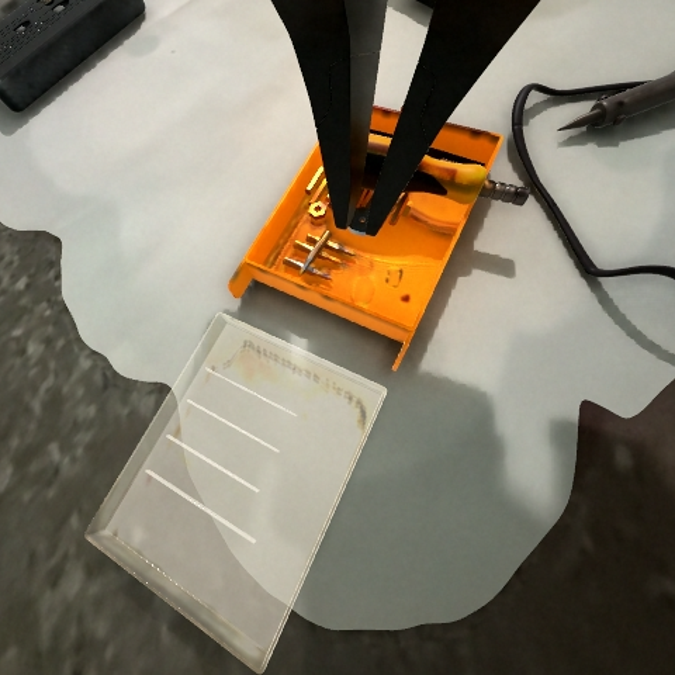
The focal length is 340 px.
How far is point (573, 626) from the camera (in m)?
0.118
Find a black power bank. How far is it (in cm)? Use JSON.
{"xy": [33, 52], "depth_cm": 24.4}
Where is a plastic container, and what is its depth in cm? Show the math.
Pixel: (168, 519)
Edge pixels: (136, 445), (324, 531)
Span in the image = √((324 - 136)² + (531 - 445)²) = 207 px
Real span ≈ 8.8 cm
Distance = focal length · real span / span in the image = 340 · 8.8 / 207 = 14.5 cm
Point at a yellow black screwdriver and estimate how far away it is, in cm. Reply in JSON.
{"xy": [473, 184], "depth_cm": 14.8}
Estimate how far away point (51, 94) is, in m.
0.262
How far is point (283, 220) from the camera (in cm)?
18.2
